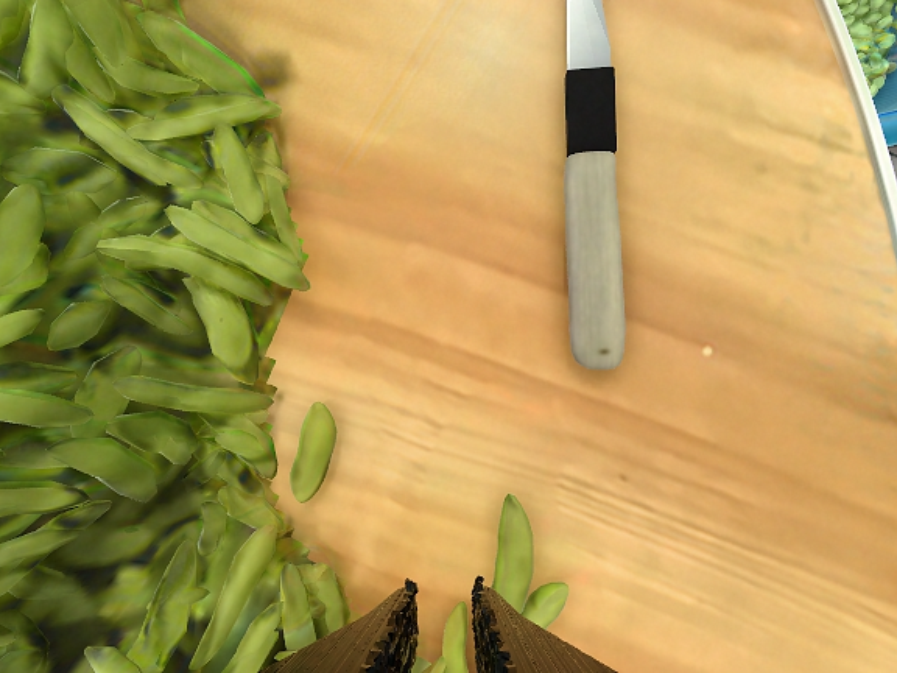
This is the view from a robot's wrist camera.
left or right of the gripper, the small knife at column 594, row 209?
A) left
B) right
B) right
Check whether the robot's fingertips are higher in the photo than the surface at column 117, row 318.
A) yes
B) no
B) no
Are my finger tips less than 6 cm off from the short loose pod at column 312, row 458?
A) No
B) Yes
A) No
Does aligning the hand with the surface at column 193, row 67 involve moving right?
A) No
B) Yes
A) No
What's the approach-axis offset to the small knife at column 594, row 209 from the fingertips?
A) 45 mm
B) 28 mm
B) 28 mm
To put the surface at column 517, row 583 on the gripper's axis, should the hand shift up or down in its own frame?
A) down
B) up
A) down
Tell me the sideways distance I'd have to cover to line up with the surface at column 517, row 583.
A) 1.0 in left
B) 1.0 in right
B) 1.0 in right
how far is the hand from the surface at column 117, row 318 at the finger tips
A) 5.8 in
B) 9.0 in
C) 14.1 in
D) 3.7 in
A) 5.8 in
